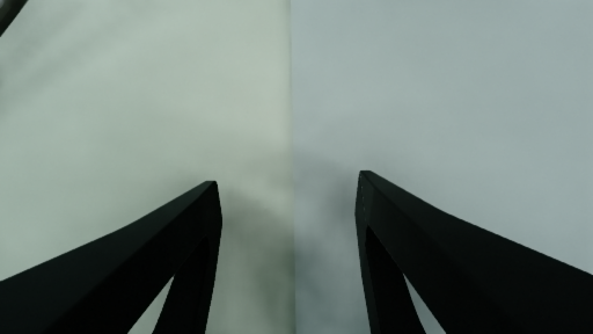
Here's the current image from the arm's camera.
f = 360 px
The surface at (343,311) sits 10.0 cm from the camera.
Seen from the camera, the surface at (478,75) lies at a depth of 9.6 cm.
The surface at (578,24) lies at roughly 9.6 cm from the camera.
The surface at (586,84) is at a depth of 9.6 cm.
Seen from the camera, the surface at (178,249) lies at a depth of 6.3 cm.
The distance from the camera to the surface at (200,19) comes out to 9.8 cm.
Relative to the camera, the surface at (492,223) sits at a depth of 9.8 cm.
